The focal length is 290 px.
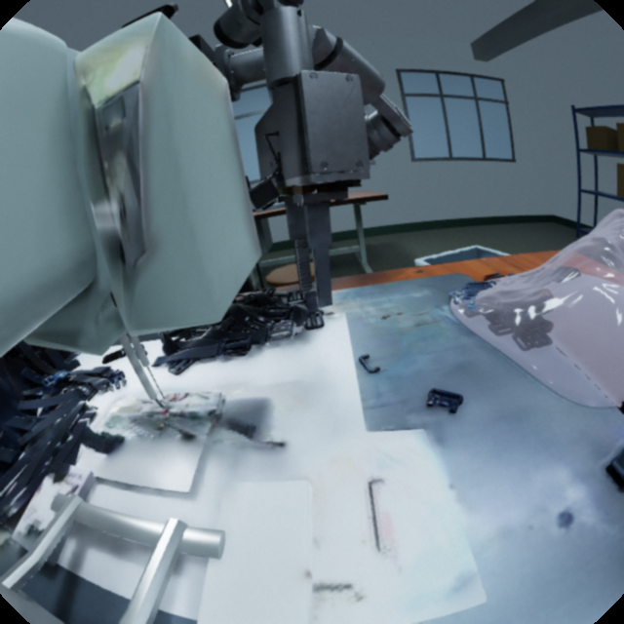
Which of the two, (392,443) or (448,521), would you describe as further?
(392,443)

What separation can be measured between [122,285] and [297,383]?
184mm

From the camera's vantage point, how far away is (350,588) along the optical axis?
0.10 metres

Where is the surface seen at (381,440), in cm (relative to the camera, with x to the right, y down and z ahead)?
(4.9, 9.0, 18.5)

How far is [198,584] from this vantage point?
0.10 meters

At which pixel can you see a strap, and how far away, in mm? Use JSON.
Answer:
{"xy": [169, 347], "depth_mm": 341}

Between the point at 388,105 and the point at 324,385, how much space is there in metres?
0.38

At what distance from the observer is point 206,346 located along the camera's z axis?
0.33 meters

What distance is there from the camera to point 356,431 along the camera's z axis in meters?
0.20

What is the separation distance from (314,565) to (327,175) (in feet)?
0.74

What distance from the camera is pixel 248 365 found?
30.0cm

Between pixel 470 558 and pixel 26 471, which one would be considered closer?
pixel 470 558

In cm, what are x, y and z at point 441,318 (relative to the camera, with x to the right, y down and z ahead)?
(15.3, 0.7, 31.9)

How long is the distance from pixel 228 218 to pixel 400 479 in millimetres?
180

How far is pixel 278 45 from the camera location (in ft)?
0.56

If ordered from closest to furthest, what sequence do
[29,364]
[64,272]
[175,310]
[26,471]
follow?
[64,272] → [175,310] → [26,471] → [29,364]

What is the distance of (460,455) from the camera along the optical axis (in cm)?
15.8

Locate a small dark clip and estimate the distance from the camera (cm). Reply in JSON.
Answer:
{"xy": [440, 402], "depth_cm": 20.0}

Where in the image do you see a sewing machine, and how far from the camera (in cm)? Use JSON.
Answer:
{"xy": [143, 169], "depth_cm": 8.7}

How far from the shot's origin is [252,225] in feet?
0.61
